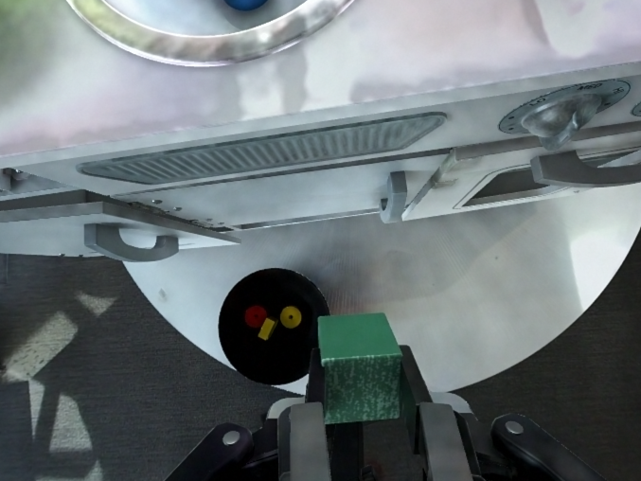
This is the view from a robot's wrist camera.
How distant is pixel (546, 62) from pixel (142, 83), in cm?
16.9
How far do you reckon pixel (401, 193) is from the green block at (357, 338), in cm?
14.1
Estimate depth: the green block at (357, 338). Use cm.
14.8
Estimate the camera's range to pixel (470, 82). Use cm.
13.6
